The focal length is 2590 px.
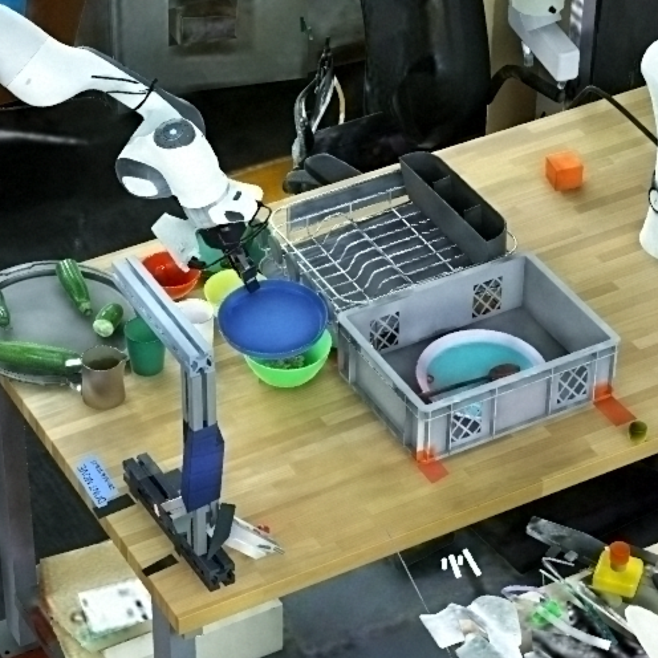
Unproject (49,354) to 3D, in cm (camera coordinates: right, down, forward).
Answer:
(-47.8, 4.4, 442.6)

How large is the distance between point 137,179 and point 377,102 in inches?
52.98

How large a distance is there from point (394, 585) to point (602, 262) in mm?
742

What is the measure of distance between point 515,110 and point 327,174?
1072mm

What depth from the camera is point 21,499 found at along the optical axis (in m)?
4.767

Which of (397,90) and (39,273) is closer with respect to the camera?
(39,273)

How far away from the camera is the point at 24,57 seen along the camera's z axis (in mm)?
4137

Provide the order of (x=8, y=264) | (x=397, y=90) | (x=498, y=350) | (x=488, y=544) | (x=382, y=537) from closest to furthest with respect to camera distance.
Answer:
(x=382, y=537) → (x=498, y=350) → (x=488, y=544) → (x=397, y=90) → (x=8, y=264)

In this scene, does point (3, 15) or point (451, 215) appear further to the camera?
point (451, 215)

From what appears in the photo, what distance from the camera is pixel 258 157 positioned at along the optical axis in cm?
631.0

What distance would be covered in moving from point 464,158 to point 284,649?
1.002m

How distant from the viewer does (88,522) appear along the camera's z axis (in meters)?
5.274

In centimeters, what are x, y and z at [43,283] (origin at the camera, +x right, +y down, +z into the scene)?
(-51.5, -8.2, 465.1)

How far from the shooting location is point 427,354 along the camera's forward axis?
4.451 metres

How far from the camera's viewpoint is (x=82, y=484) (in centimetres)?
423.0

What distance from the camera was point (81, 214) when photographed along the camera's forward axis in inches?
240.80

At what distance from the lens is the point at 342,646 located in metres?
4.789
